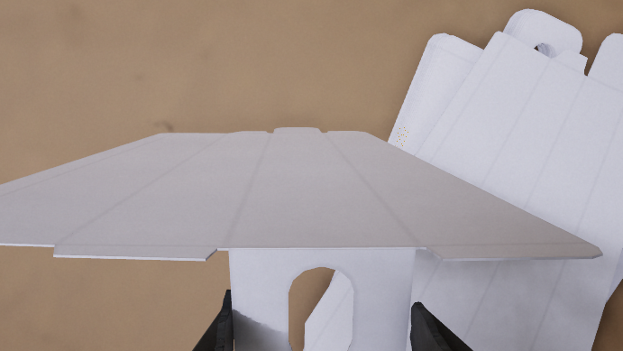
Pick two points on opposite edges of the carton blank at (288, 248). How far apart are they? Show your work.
Real size ≈ 9.6 cm
Edges: (54, 248), (599, 248)
Apparent size = 599 - 54 = 545 px
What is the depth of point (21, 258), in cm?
36.8
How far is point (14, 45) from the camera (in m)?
0.379
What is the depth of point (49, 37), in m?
0.380
